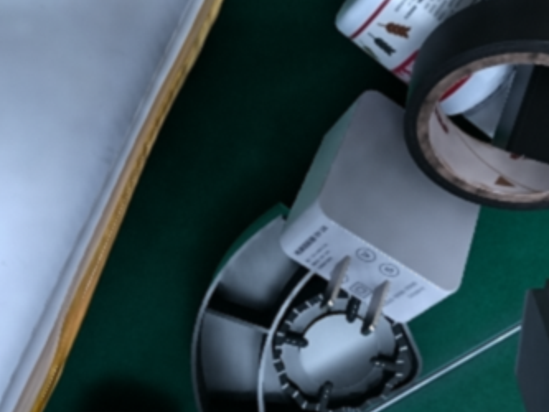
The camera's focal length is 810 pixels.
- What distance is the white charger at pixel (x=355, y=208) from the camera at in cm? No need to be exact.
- 21 cm
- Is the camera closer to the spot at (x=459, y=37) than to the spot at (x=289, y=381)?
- yes
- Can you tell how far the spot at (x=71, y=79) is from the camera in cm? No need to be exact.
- 24 cm
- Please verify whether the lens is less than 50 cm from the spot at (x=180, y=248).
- yes
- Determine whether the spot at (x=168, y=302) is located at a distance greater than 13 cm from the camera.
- yes
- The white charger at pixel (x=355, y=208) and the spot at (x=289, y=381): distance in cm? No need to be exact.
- 6 cm
